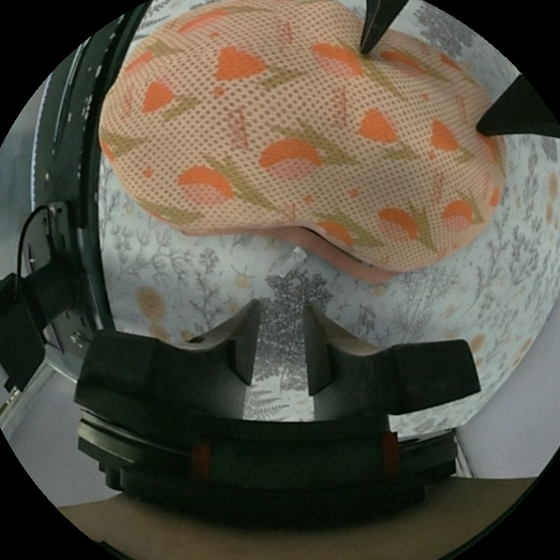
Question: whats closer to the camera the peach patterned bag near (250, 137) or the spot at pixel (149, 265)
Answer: The peach patterned bag near (250, 137)

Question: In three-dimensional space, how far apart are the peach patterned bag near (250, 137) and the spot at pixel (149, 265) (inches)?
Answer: Approx. 5.9 inches

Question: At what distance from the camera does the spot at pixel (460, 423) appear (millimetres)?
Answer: Approx. 308 millimetres

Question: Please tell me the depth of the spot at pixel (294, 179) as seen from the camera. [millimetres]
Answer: Approx. 112 millimetres

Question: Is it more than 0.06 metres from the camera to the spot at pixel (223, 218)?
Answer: Yes

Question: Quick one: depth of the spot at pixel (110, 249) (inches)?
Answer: Approx. 6.9 inches

